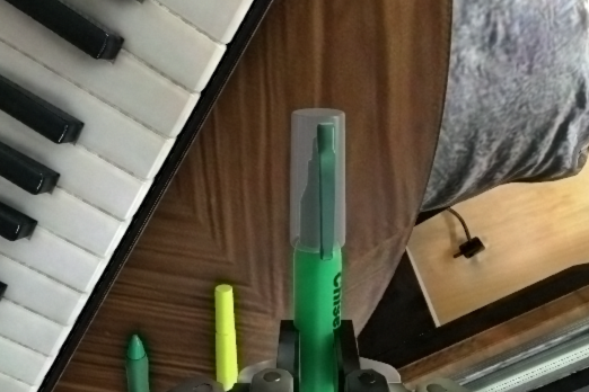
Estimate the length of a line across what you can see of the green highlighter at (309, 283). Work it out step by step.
Actual size ≈ 1.6 cm
Opposite edges: (293, 283), (340, 283)
Apparent size = 340 − 293 = 47 px
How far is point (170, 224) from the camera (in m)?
0.252
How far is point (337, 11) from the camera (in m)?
0.213
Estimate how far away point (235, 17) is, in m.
0.176
